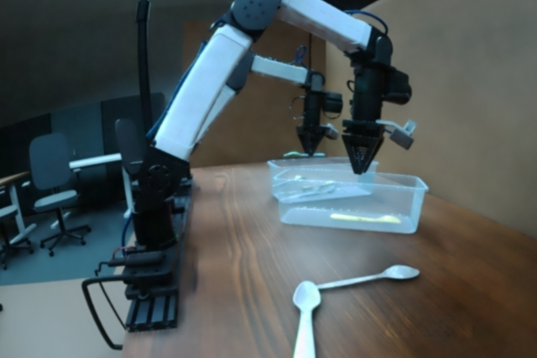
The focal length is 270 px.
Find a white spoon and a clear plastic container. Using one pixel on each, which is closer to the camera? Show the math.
White spoon: pixel (307, 298), depth ≈ 33.0 cm
Clear plastic container: pixel (393, 208), depth ≈ 51.1 cm
Comparison: 33.0 < 51.1
Closer to the camera: white spoon
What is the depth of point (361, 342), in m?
0.260
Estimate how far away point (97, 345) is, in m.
0.976
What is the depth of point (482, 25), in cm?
48.4
